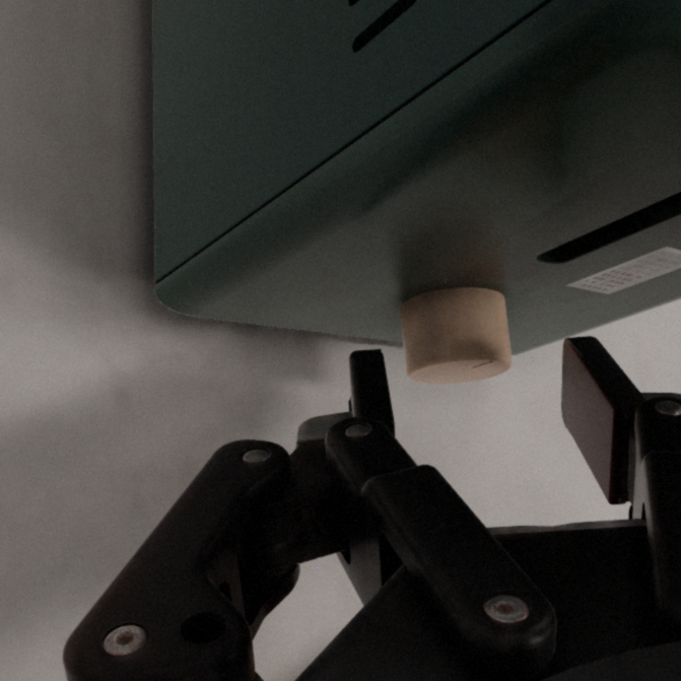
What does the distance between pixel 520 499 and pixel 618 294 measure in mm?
91

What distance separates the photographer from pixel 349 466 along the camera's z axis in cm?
15.1

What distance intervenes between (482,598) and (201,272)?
4.68 inches

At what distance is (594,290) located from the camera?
23.0 centimetres

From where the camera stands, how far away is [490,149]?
0.150 meters

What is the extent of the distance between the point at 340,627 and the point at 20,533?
0.301ft

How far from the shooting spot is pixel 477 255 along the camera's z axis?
19.9 cm

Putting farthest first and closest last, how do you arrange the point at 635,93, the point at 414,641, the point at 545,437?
the point at 545,437, the point at 635,93, the point at 414,641

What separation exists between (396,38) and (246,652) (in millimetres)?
103

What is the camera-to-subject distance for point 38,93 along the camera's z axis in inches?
9.27

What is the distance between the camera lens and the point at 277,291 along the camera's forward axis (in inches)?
8.43

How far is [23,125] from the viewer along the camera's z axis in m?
0.231

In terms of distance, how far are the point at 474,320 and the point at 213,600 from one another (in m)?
0.117

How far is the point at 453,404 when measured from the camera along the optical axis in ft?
0.956

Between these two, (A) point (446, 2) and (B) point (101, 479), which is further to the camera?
(B) point (101, 479)

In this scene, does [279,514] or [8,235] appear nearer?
[279,514]

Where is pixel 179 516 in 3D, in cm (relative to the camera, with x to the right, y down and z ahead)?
(-2.5, 2.8, 13.9)

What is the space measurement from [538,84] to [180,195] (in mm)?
111

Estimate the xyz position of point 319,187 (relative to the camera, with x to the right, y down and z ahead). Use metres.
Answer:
(-0.004, -0.029, 0.169)

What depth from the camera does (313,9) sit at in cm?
17.6

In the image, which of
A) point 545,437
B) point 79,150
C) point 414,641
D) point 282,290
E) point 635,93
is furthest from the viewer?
point 545,437

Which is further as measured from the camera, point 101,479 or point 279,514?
point 101,479

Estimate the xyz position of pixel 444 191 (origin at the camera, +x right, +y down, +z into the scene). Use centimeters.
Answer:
(1.9, -2.8, 16.5)
